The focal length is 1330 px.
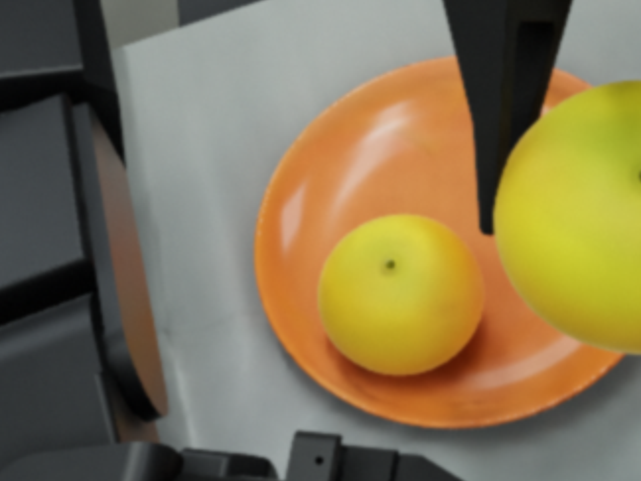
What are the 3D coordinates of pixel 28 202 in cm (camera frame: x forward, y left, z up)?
(49.7, 10.9, 1.4)

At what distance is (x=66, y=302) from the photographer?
0.464m

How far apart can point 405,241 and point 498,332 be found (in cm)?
7.2

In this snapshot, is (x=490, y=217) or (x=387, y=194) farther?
(x=387, y=194)

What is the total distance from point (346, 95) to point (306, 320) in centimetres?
12.2

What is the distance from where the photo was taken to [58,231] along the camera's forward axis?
0.481 m

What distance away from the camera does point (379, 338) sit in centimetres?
58.0

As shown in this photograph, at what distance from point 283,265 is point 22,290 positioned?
0.203 meters

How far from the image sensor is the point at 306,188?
67.3cm

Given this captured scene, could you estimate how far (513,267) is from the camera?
34.9 cm

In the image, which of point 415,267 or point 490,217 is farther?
point 415,267

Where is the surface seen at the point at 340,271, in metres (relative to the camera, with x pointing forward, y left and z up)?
(0.593, -0.009, -0.014)

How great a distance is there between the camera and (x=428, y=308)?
22.72 inches

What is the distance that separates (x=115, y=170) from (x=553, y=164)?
0.825ft

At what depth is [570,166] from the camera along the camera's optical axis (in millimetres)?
337

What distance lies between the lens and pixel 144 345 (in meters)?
0.474

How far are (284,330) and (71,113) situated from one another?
0.516ft

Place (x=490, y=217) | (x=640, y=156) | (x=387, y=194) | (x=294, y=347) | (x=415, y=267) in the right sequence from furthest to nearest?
(x=387, y=194) > (x=294, y=347) > (x=415, y=267) > (x=490, y=217) > (x=640, y=156)

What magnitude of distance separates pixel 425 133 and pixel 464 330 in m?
0.131

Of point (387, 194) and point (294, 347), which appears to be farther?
point (387, 194)

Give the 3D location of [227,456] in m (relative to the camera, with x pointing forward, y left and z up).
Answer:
(0.427, 0.030, -0.070)

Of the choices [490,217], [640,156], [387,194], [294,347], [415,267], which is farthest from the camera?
[387,194]

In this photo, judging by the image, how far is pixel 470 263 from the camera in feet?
1.947
